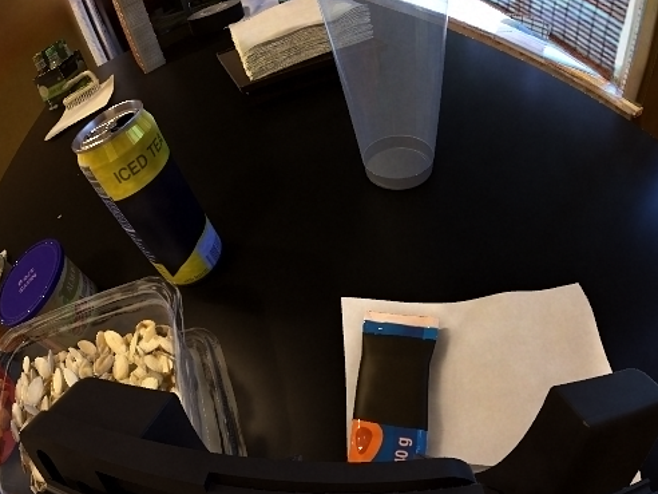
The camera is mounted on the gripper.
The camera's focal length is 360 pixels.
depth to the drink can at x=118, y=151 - 175 mm
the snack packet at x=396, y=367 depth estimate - 193 mm
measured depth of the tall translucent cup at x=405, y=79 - 214 mm
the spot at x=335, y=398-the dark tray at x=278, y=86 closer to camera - The spot at x=335, y=398
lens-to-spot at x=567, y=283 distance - 216 mm
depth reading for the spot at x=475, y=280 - 235 mm
